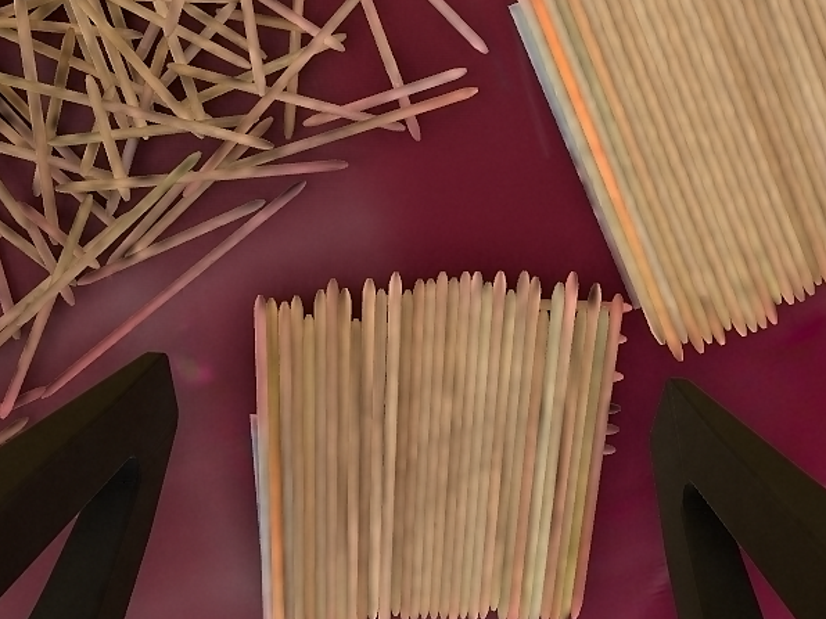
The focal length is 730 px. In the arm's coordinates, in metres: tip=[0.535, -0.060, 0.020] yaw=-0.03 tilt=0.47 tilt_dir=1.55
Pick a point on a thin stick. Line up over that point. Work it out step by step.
Thin stick: pixel (107, 342)
Spot straight below the gripper: (418, 372)
Gap right in the image ~ -0.053 m
Gap up in the image ~ 0.002 m
Image right, in the arm's axes = (cos(yaw), sin(yaw)) = (cos(-0.03), sin(-0.03)) = (1.000, -0.030)
Image up, in the arm's axes = (-sin(yaw), cos(yaw)) = (0.030, 1.000)
Move = gap right * image right + gap up * image up = -0.053 * (1.000, -0.030) + 0.002 * (0.030, 1.000) = (-0.053, 0.004) m
Goal = tip + move = (0.535, -0.060) + (-0.053, 0.004) = (0.482, -0.056) m
Length of the move = sqrt((-0.053)**2 + 0.004**2) = 0.053 m
Lined up already (within 0.02 m)? 0.053 >= 0.02, so no
